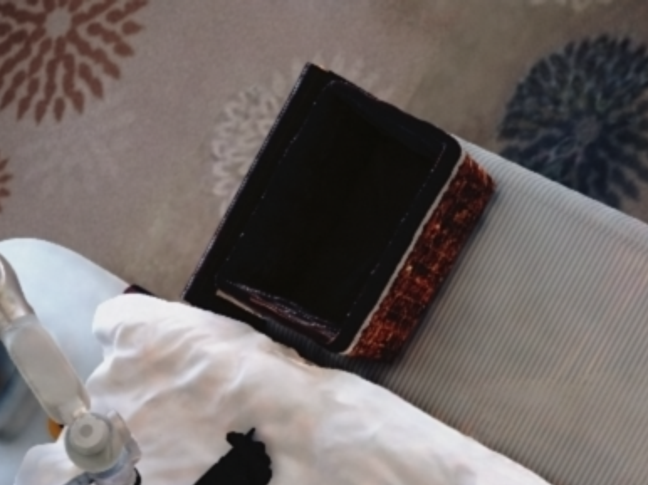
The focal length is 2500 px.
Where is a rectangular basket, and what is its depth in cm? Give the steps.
Pixel: (395, 217)
Opposite edges: (298, 334), (419, 119)
Apparent span = √((419 - 298)² + (334 - 119)²) = 247 px
Real span ≈ 42.4 cm
Depth = focal length · real span / apparent span = 2500 · 42.4 / 247 = 429.1 cm
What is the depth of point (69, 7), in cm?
562.4
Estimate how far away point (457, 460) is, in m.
4.136
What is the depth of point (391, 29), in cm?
515.1
